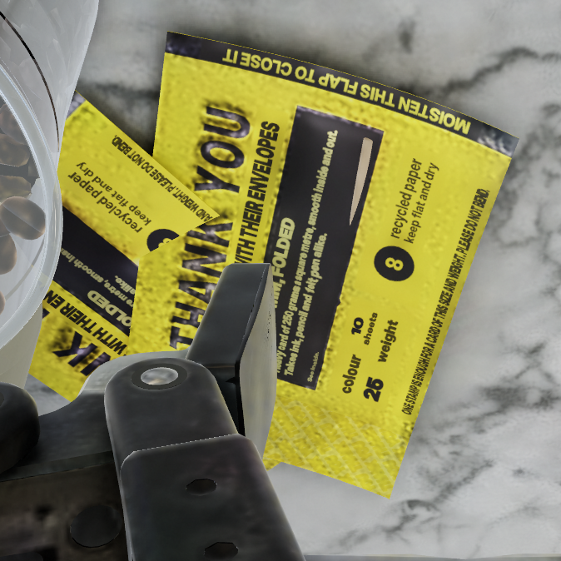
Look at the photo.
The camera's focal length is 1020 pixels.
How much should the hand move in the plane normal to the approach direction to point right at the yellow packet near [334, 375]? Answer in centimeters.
To center the yellow packet near [334, 375] on the tool axis, the gripper moves 2.2 cm to the left and 9.3 cm down.
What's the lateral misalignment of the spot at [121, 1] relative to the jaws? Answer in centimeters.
For the spot at [121, 1]: 8.0 cm to the left.
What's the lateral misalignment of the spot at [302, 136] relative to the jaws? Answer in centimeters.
For the spot at [302, 136]: 2.9 cm to the left.
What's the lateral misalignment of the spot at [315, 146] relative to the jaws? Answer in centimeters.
For the spot at [315, 146]: 2.5 cm to the left.
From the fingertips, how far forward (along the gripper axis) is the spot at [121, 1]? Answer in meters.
Still 0.154 m.
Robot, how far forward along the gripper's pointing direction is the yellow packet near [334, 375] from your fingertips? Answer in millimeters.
Estimated 168 mm.
